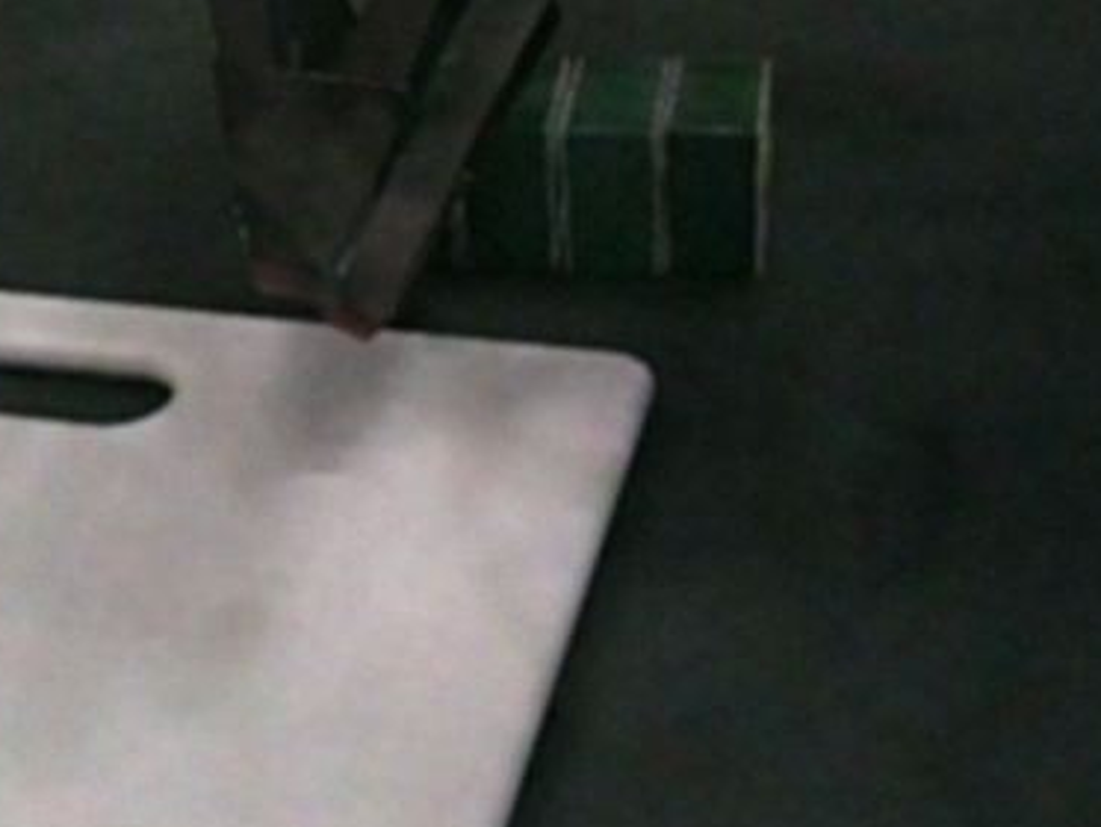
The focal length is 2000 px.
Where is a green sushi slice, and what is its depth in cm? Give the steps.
Position in the image: (615, 143)
Edge pixels: (615, 59), (615, 277)
Size in the image = 277 - 59 = 218 px
Real size ≈ 5.0 cm
Distance = focal length * real size / size in the image = 2000 * 5.0 / 218 = 45.9 cm
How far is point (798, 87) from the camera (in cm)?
52.2
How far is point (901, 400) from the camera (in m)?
0.40
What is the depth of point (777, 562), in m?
0.36
